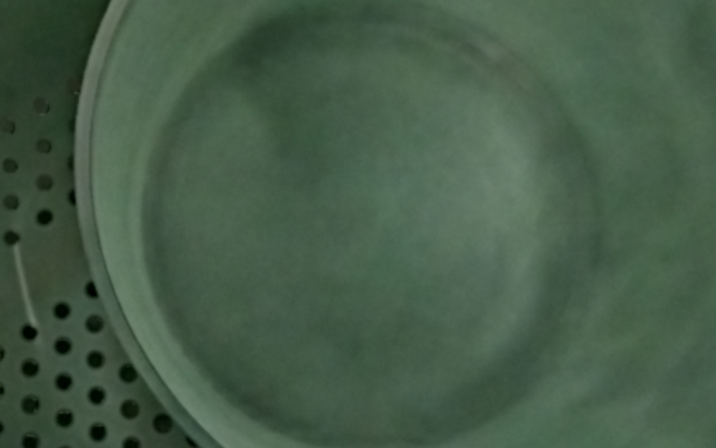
I'd like to know the distance between point x=583, y=56 and the green mug @ x=608, y=163. Give it in cm. Return JSON. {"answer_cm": 2.6}
Can you tell how far point x=302, y=259 is from the camera? Give it in cm. Return JSON. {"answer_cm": 26.1}
distance from camera to the green mug @ x=608, y=163? Give it in cm. Return JSON. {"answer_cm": 26.4}
Depth estimate for point x=609, y=287, please. Give it in cm. Return JSON. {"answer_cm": 26.1}
How far into the scene is point x=158, y=173, counting from the camera? Give it in cm. Return JSON. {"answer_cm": 25.6}
